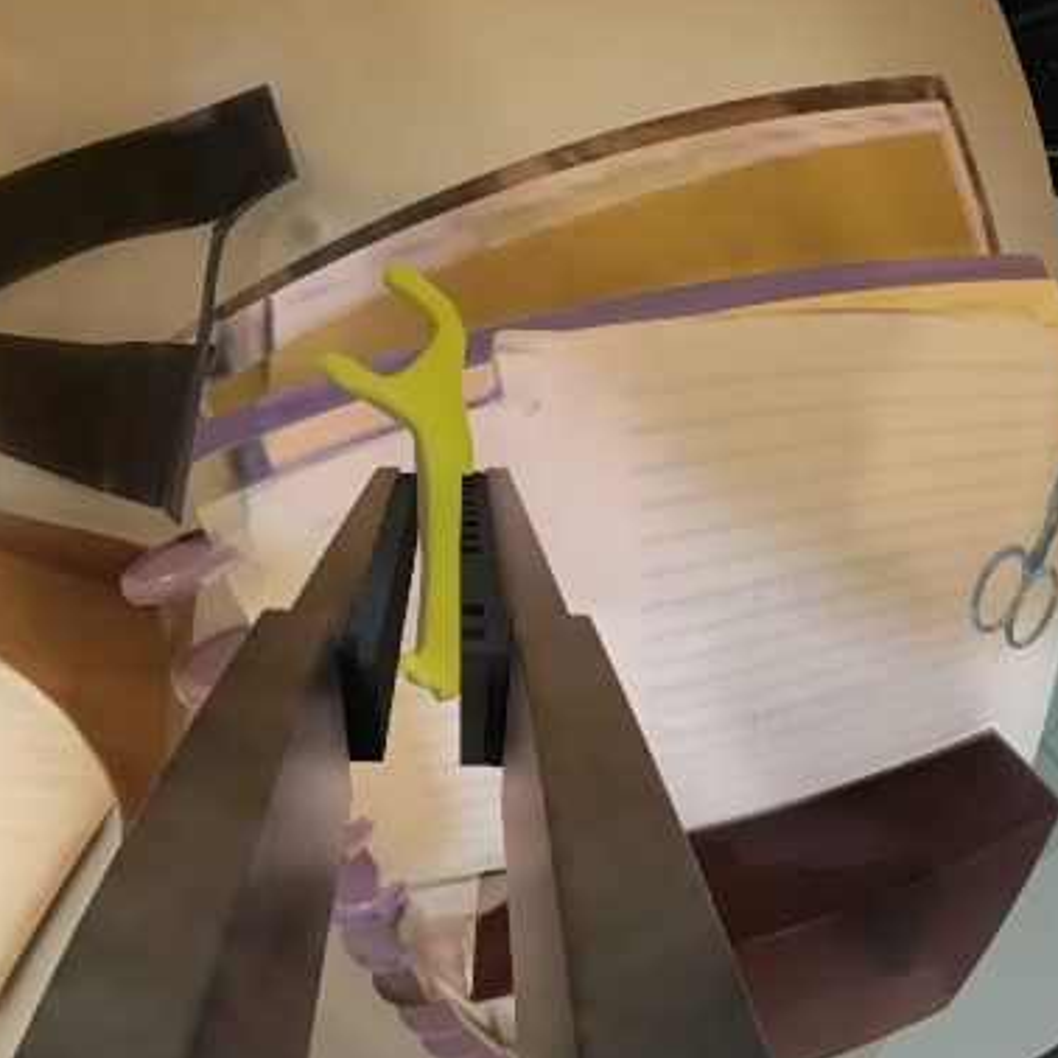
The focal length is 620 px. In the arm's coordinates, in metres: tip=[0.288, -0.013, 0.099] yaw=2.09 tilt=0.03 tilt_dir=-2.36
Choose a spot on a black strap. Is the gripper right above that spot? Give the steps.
Black strap: at (138, 432)
Going straight down, the gripper lands at: (445, 478)
Gap right in the picture ≈ -0.058 m
Gap up in the picture ≈ 0.012 m
Picture right, in the arm's axes = (cos(yaw), sin(yaw)) = (cos(2.09), sin(2.09)) = (-0.496, 0.868)
Picture up, in the arm's axes = (-sin(yaw), cos(yaw)) = (-0.868, -0.496)
Move = gap right · picture right + gap up · picture up = -0.058 · (-0.496, 0.868) + 0.012 · (-0.868, -0.496) = (0.018, -0.056) m
New position = tip + move = (0.288, -0.013) + (0.018, -0.056) = (0.306, -0.069) m
Length of the move = √(0.018² + (-0.056)²) = 0.059 m
Lined up (within 0.02 m)? 0.059 ≥ 0.02, so no
